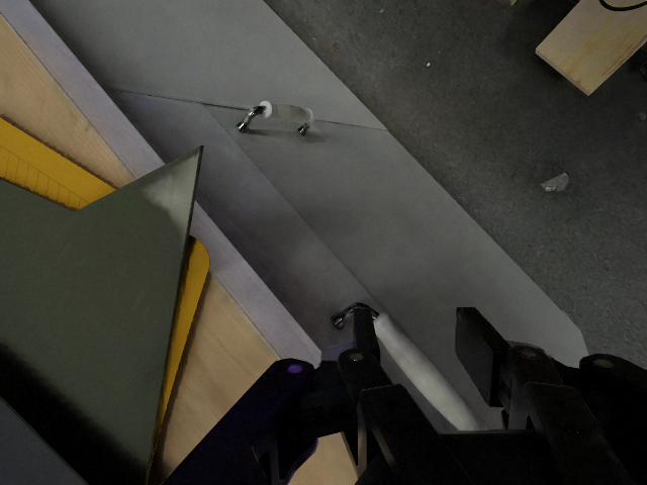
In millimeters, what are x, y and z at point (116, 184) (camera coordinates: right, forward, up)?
(-116, 221, 33)

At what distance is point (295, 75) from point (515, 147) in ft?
1.773

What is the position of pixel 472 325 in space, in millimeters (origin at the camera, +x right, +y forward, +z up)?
(55, 146, -31)

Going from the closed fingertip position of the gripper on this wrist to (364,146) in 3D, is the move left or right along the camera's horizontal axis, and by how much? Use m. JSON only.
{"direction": "right", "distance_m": 0.033}

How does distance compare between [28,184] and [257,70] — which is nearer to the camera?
[28,184]

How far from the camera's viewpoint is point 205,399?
0.226 m

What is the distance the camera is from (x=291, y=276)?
285 mm

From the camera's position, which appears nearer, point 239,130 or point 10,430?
point 10,430

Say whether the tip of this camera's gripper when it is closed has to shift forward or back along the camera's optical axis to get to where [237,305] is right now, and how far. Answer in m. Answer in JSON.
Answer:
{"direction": "forward", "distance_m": 0.033}

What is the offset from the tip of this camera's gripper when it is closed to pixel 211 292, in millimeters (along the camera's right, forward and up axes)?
(-96, 39, 10)

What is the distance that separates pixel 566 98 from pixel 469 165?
23.5cm

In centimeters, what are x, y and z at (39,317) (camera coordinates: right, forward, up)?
(-18.6, 25.8, -4.9)

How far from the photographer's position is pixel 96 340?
0.238 metres

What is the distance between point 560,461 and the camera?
0.244 ft

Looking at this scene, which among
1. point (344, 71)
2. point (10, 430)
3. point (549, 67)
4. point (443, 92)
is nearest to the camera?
point (10, 430)

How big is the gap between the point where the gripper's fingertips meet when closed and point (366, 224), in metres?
0.287

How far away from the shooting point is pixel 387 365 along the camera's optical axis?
0.288m

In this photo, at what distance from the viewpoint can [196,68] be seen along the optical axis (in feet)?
1.413

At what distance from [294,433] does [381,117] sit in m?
1.004

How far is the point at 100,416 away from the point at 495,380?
245mm

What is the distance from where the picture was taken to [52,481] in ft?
0.690

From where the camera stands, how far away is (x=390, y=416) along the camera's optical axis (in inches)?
3.46

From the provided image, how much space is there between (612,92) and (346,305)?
0.847 m

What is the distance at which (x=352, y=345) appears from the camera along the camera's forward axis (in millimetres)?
140

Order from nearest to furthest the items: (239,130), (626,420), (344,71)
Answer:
(626,420)
(239,130)
(344,71)

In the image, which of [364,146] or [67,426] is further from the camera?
[364,146]

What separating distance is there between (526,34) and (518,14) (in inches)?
1.85
